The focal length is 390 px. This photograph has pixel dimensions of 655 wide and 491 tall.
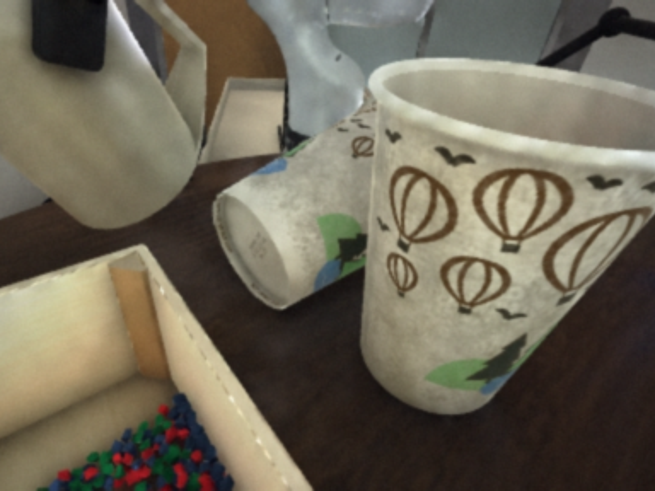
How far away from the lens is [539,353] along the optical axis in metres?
0.189

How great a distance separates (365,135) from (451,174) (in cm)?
10.0

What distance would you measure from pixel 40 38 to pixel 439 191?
13.3 centimetres

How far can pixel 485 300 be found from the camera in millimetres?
112

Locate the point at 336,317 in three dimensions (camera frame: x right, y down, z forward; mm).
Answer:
(4, 36, 193)

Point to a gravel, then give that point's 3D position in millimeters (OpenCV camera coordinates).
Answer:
[183,411], at (-49, 57, 129)

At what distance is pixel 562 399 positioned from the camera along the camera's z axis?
0.170m

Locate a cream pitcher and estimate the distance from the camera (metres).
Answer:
(130, 123), 0.160 metres

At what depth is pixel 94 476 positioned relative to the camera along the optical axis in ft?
0.378

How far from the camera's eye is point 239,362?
16.6 centimetres

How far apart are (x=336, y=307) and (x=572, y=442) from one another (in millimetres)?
107

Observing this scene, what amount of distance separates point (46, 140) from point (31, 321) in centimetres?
7.5

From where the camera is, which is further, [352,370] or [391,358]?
[352,370]

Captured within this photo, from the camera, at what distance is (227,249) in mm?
202

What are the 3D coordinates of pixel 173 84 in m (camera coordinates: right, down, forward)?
(-0.090, -0.094, 0.220)

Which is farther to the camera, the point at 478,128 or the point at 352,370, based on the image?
the point at 352,370

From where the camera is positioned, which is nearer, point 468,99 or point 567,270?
point 567,270

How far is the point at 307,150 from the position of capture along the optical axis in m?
0.181

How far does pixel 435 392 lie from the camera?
0.146m

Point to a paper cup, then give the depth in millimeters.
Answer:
(544, 147), 79 millimeters
